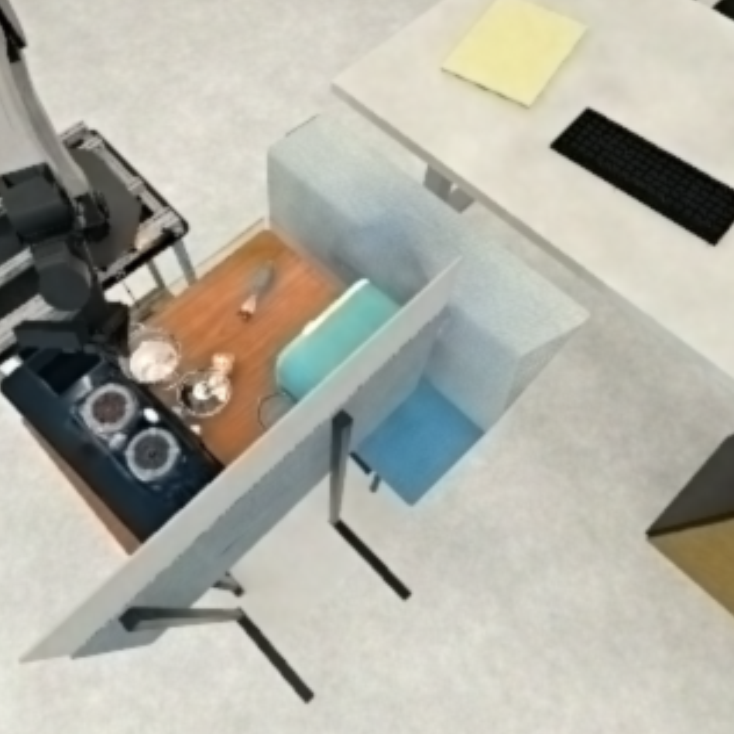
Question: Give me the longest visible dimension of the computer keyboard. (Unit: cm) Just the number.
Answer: 35.6

